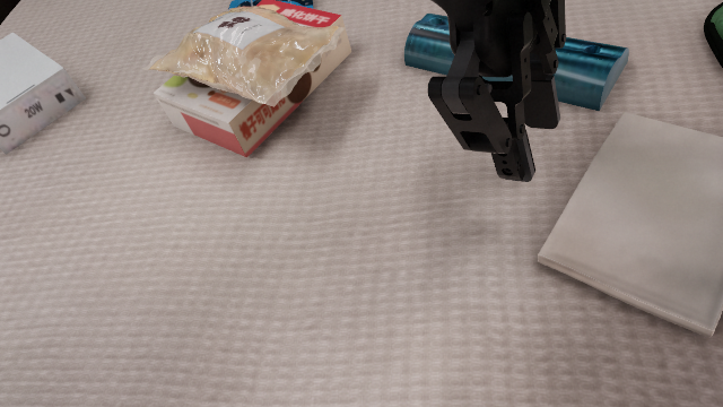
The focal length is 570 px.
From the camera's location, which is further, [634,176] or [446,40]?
[446,40]

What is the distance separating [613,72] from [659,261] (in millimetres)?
161

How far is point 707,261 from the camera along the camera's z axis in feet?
1.052

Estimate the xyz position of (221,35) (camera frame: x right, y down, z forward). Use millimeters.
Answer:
(-108, -130, 444)

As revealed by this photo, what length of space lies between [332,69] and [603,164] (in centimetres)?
25.5

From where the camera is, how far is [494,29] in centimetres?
27.6

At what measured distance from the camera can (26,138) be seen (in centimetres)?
56.3

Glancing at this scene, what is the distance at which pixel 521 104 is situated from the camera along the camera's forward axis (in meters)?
0.313

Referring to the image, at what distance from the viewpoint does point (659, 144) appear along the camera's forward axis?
0.380 metres

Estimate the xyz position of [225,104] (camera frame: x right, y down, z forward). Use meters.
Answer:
(-0.109, -0.079, 0.462)

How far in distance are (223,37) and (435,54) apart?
6.82 inches

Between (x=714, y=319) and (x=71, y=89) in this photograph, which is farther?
(x=71, y=89)

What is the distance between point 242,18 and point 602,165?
0.291 m

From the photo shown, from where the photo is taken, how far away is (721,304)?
0.304 metres

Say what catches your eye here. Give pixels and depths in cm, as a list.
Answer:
- cream flat box (665, 261): 32.6 cm

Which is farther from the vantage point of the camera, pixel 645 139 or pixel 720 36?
pixel 720 36

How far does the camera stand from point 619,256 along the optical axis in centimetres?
33.5

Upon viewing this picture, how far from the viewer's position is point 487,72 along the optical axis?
0.303 metres
